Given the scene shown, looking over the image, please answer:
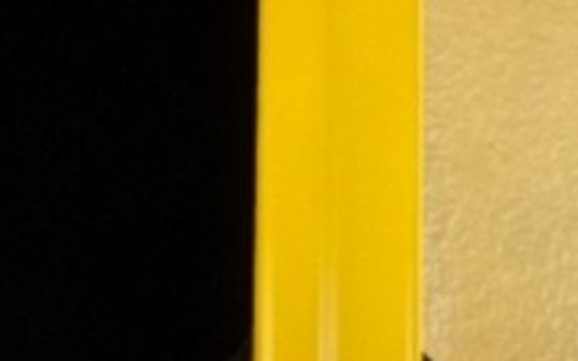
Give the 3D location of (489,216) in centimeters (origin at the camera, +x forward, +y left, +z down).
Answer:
(21.4, -3.6, 0.7)

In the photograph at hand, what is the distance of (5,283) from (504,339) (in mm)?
94

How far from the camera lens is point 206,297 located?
22.9 centimetres

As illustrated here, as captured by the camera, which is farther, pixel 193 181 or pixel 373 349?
pixel 193 181

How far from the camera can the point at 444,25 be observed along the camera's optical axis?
0.22 metres

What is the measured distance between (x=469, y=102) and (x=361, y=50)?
0.387 feet

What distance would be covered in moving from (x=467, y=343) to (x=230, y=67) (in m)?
0.07

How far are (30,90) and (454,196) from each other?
0.273 feet

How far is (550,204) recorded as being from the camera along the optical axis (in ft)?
0.70

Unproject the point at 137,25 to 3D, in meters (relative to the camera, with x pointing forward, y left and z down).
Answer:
(0.230, 0.029, -0.030)

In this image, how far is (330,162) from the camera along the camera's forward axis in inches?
3.93

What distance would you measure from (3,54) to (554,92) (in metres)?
0.10

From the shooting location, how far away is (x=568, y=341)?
213mm

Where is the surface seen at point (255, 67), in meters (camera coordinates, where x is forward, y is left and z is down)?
(0.229, 0.006, -0.022)

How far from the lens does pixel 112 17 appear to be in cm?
23.0

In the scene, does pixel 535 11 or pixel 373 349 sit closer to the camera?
pixel 373 349

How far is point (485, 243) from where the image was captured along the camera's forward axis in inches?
8.44

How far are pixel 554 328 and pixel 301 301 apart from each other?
0.12 m

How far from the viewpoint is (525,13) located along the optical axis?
0.708ft

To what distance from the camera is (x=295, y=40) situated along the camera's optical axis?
100 millimetres
